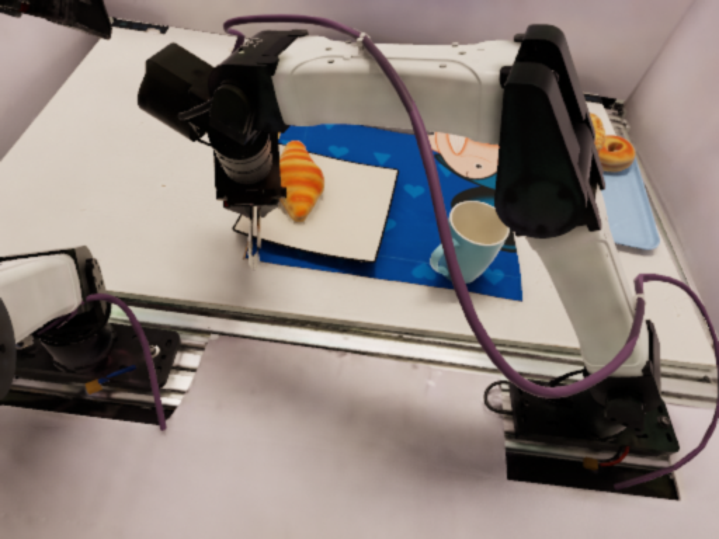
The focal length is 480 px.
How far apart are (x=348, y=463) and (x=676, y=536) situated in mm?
372

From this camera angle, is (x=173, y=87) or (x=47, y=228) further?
(x=47, y=228)

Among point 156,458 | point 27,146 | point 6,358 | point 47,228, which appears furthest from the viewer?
point 27,146

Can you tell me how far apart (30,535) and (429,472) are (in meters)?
0.402

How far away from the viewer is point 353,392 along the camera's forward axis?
0.588 m

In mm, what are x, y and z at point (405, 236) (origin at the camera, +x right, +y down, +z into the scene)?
(72, -52, 760)

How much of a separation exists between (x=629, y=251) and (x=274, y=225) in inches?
23.28

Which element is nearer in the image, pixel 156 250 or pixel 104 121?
pixel 156 250

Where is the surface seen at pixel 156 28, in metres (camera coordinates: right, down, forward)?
(-0.444, -0.527, 1.051)

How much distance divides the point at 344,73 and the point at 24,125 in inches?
31.42

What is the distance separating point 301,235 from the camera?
28.38 inches

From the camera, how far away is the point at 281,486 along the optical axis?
513 millimetres

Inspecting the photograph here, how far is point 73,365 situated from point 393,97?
0.447 metres

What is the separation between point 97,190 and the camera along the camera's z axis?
74.2cm

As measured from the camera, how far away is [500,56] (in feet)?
1.064

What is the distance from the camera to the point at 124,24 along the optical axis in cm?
104.4

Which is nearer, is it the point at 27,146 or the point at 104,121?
the point at 27,146

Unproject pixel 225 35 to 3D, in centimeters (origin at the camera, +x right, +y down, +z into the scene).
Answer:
(-29.9, -52.1, 107.0)

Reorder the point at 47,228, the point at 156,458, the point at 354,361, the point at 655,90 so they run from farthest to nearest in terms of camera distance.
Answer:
the point at 655,90
the point at 47,228
the point at 354,361
the point at 156,458

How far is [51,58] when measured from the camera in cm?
91.9

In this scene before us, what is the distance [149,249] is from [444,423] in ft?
1.537

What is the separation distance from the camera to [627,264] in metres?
0.790

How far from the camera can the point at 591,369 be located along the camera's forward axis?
1.565 ft
